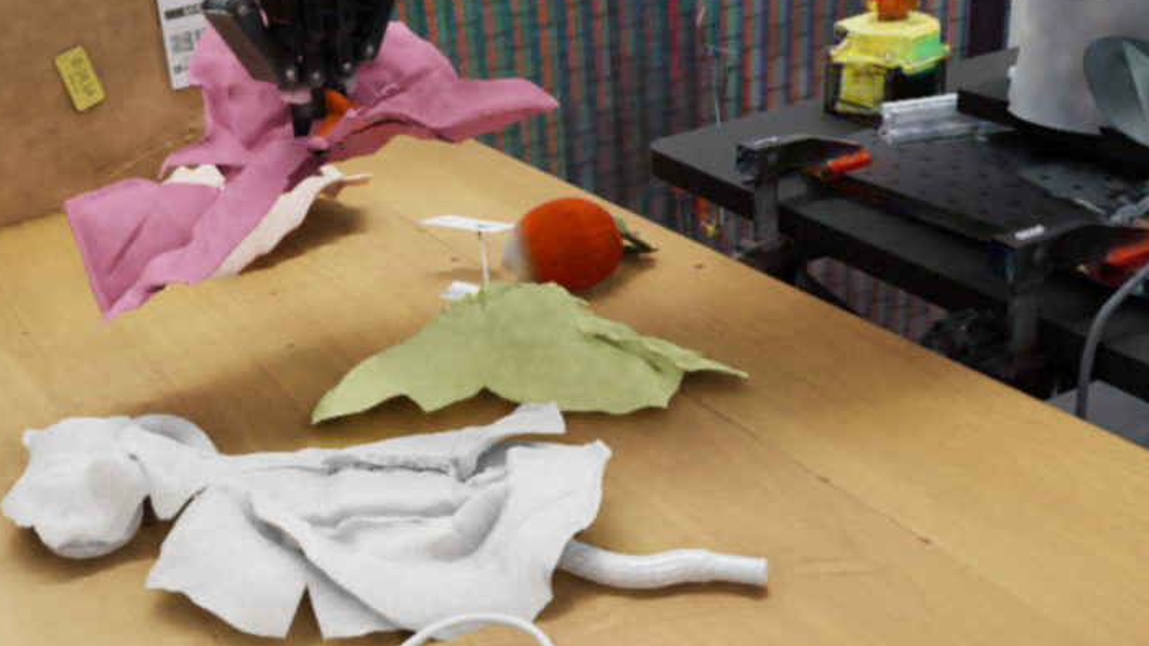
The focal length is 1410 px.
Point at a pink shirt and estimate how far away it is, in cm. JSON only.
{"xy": [416, 79], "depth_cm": 81.6}
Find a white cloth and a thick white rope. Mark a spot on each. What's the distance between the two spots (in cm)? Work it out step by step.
White cloth: pixel (431, 536), depth ~ 62.6 cm
Thick white rope: pixel (613, 566), depth ~ 62.2 cm
Difference across the image ~ 8.1 cm
Depth difference = 62.6 - 62.2 = 0.4 cm
Total distance = sqrt(difference across the image**2 + depth difference**2) = sqrt(8.1**2 + 0.4**2) = 8.1 cm
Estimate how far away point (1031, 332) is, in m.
0.786
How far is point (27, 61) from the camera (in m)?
1.143
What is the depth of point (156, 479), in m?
0.677
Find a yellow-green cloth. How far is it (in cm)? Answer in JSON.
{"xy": [492, 346], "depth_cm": 80.6}
